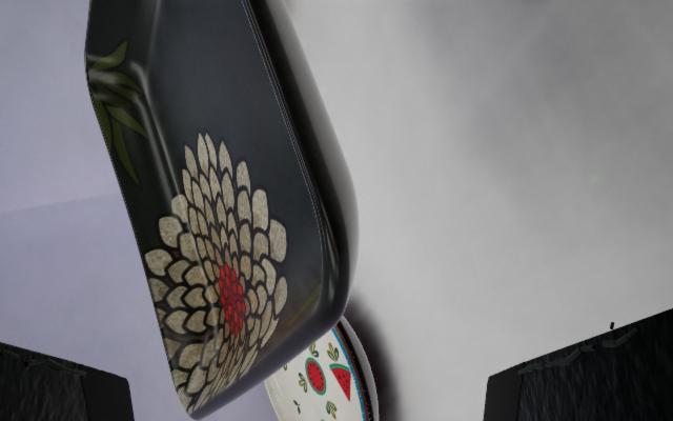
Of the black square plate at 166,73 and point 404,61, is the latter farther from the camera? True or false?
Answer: True.
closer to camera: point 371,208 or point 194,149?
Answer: That would be point 194,149.
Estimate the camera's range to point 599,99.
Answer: Roughly 311 millimeters.
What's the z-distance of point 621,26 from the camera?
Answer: About 293 millimeters.
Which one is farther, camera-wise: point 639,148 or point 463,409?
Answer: Point 463,409 is further.
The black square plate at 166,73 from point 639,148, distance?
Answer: Roughly 224 millimeters.
